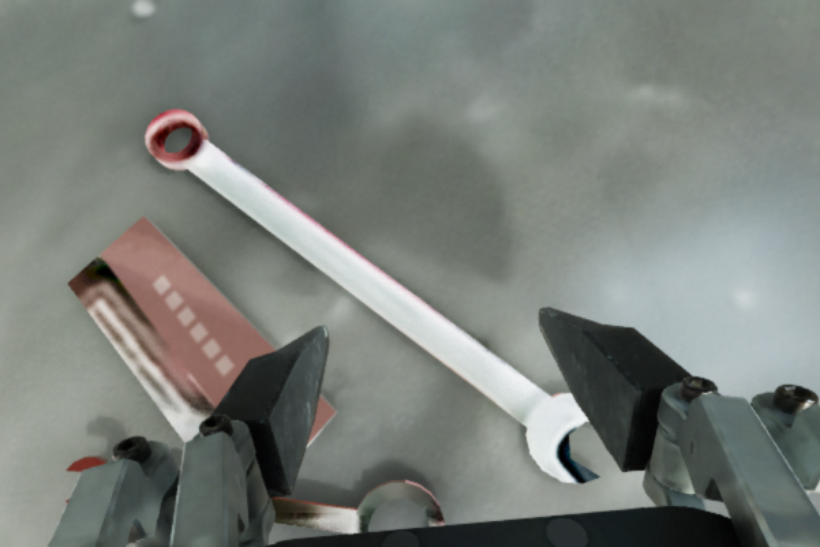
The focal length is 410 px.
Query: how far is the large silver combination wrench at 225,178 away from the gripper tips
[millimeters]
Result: About 103 mm from the large silver combination wrench at 225,178.
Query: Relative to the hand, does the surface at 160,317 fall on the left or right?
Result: left
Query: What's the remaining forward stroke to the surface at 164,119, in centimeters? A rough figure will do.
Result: I'd say 6 cm.
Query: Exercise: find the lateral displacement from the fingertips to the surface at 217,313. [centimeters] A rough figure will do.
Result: 8 cm left or so.
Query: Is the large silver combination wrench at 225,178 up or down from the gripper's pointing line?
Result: To aim directly at the large silver combination wrench at 225,178, the end effector must shift, in its own frame, up.
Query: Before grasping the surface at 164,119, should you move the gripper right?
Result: No
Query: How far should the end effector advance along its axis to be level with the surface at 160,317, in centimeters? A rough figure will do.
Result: 2 cm more.
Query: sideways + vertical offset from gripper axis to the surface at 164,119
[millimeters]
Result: Aligning the claw with the surface at 164,119 in the gripper frame takes 107 mm left and 63 mm up.
